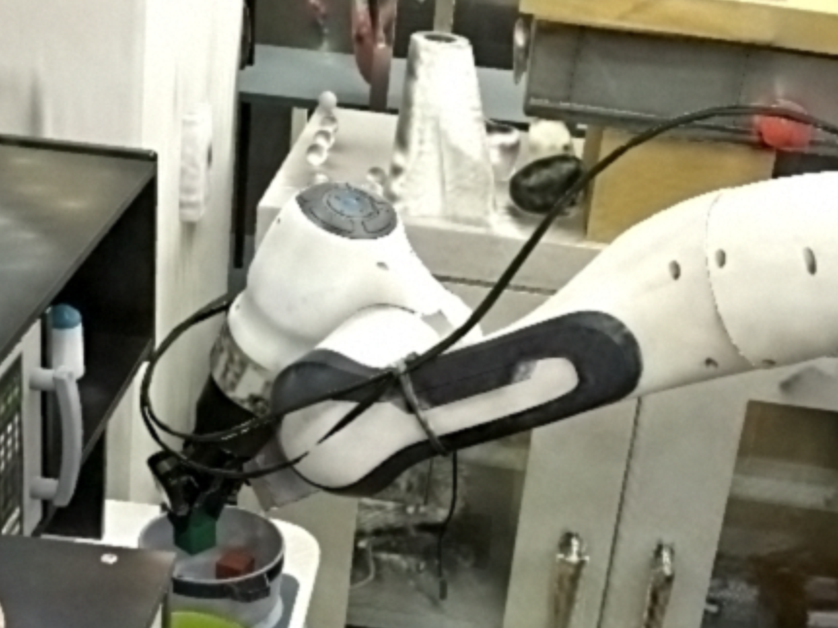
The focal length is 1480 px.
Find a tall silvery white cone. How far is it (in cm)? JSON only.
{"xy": [442, 100], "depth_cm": 160.1}
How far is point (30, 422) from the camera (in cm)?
94.1
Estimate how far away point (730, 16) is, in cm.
152.5
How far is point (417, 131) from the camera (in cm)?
161.7
